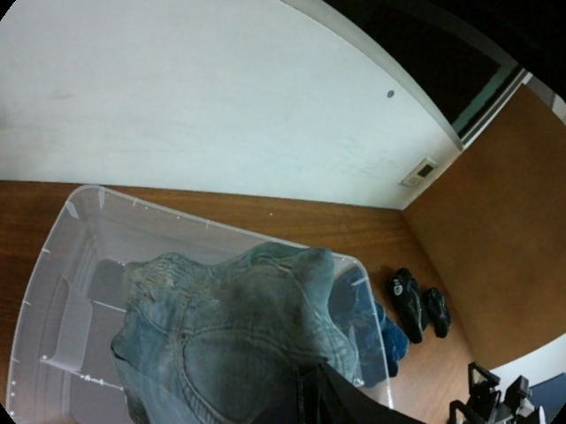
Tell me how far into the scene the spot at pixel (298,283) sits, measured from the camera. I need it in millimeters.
102
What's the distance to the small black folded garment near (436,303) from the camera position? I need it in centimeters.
55.4
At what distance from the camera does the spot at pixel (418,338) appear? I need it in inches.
17.5
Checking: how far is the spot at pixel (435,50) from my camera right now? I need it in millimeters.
363
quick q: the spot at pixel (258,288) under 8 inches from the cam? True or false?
True.
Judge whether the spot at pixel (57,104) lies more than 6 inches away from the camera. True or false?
True.
